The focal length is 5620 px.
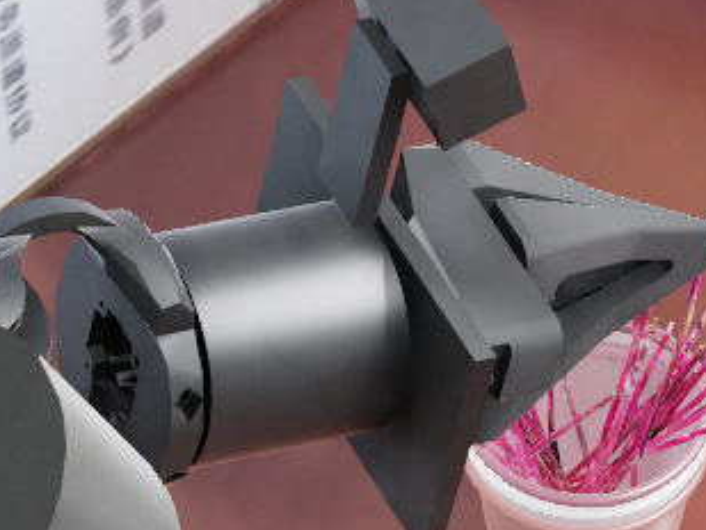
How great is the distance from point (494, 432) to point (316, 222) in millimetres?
77

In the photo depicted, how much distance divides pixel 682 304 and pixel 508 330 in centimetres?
28.4

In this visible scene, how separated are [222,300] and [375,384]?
4.6cm

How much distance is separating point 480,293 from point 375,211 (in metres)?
0.033

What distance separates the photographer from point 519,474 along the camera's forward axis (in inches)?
58.21

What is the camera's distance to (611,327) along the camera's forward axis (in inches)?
55.20

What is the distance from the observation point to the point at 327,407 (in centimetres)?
134.0

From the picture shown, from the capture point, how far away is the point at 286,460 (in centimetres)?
156.8

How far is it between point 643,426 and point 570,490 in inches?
1.15

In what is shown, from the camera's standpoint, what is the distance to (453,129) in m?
1.301

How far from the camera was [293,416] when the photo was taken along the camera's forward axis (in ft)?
4.385

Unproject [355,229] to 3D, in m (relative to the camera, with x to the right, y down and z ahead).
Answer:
(0.001, -0.008, 1.348)

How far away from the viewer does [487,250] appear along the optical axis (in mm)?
1348

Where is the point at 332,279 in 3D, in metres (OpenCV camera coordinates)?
(-0.005, 0.004, 1.336)

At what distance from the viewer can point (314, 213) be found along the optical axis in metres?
1.352

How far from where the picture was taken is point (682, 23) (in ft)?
5.512

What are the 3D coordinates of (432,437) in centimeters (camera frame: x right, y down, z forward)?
(1.9, 4.1, 134.2)

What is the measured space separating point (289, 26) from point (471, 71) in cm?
39.7
